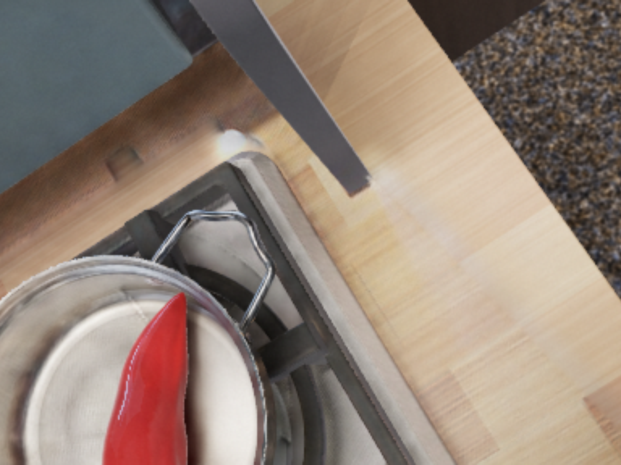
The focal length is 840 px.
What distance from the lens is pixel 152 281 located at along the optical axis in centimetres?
25.3

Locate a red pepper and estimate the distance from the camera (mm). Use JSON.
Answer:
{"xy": [160, 344], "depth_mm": 251}

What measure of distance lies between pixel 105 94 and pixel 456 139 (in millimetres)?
118

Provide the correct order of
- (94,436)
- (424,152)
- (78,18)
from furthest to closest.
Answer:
(424,152), (94,436), (78,18)

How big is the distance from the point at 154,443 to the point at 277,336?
52 millimetres

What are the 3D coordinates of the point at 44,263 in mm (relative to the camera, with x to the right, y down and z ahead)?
(-99, 12, 319)

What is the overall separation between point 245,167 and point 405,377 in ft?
0.297

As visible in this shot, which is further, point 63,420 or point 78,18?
point 63,420

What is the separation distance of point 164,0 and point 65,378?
0.128 metres

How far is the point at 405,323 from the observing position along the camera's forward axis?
11.13 inches

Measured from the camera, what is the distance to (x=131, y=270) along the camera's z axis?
0.247 metres

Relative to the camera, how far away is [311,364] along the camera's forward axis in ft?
0.871

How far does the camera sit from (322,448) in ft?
0.839

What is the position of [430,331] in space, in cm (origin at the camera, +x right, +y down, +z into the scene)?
(4.0, 3.3, 28.0)

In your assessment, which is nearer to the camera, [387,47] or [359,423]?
[359,423]

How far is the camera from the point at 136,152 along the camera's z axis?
1.044 feet

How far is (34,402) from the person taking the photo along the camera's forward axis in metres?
0.274

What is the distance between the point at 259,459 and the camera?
22.7 centimetres
